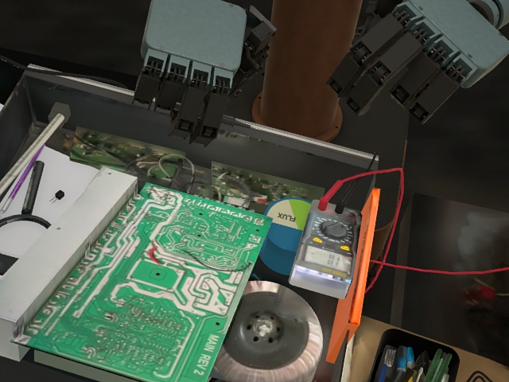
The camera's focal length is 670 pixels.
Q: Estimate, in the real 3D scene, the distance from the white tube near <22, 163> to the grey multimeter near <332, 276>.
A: 39.5 cm
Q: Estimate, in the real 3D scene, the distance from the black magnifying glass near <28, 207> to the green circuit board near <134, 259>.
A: 19.6 cm
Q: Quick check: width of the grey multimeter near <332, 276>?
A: 6.3 cm
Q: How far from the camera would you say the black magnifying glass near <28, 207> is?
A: 80.1 cm
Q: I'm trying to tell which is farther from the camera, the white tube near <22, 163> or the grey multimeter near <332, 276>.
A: the white tube
